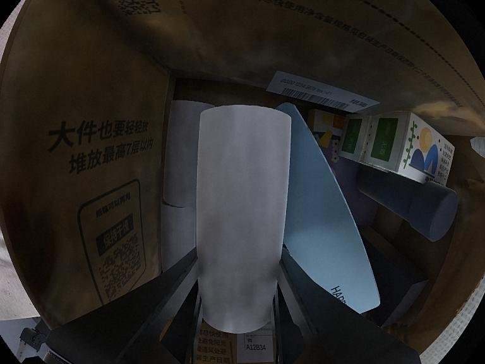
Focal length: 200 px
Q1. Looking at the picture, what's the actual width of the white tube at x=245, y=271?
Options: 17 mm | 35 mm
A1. 35 mm

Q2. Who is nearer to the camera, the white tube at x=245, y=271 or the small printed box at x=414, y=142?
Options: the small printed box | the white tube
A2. the white tube

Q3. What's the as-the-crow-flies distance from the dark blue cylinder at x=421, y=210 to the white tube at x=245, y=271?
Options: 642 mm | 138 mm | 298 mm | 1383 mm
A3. 138 mm

